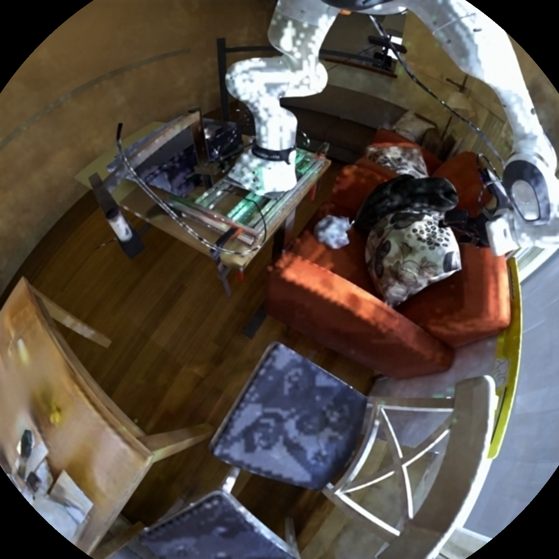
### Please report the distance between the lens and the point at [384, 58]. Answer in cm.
59.1 cm

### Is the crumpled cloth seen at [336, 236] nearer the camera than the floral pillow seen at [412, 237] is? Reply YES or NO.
NO

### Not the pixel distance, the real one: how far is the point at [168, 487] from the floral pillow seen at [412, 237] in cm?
159.9 cm

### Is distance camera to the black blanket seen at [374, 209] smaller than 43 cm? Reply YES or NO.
NO

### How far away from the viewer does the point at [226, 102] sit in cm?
77.8 cm

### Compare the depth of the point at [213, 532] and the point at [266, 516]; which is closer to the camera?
the point at [213, 532]

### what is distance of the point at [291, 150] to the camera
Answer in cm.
56.5 cm

